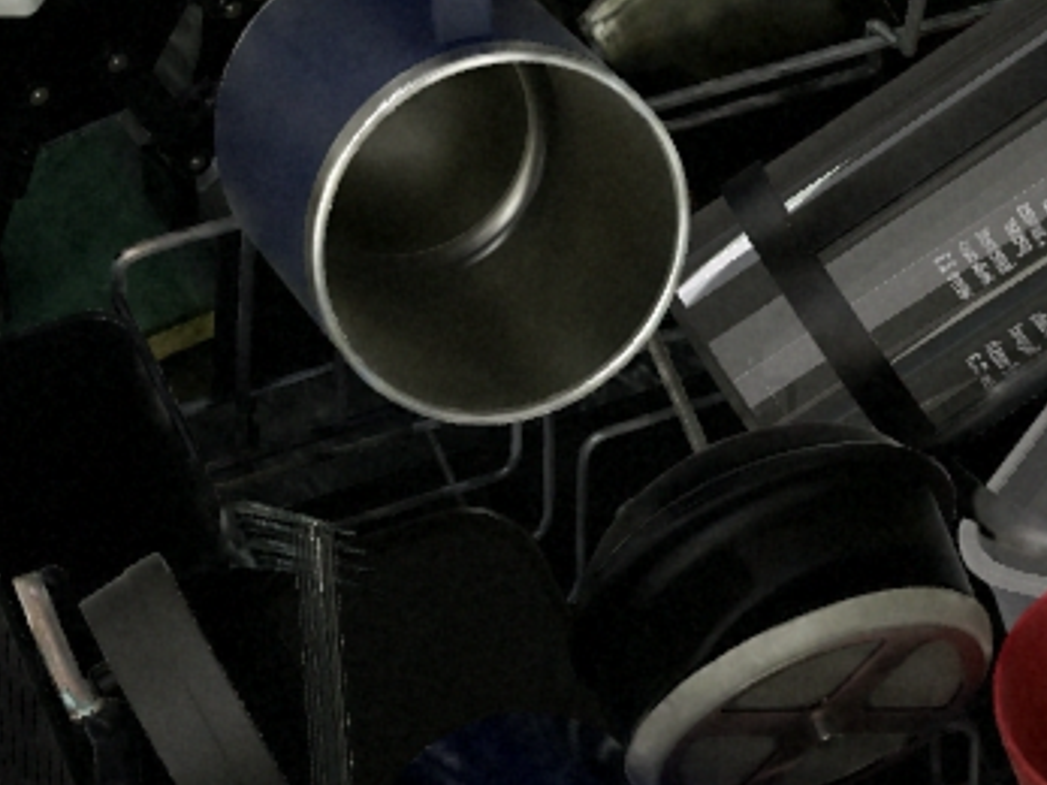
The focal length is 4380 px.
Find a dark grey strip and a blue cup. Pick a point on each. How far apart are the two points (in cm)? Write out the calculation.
Dark grey strip: pixel (188, 708), depth ≈ 101.2 cm
Blue cup: pixel (372, 185), depth ≈ 105.3 cm
Difference across the image ≈ 12.7 cm
Depth difference = 105.3 - 101.2 = 4.1 cm
Straight-line distance = √(difference across the image² + depth difference²) = √(12.7² + 4.1²) = 13.3 cm
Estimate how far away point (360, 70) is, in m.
0.983
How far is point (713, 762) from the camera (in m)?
1.071
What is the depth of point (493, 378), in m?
1.015
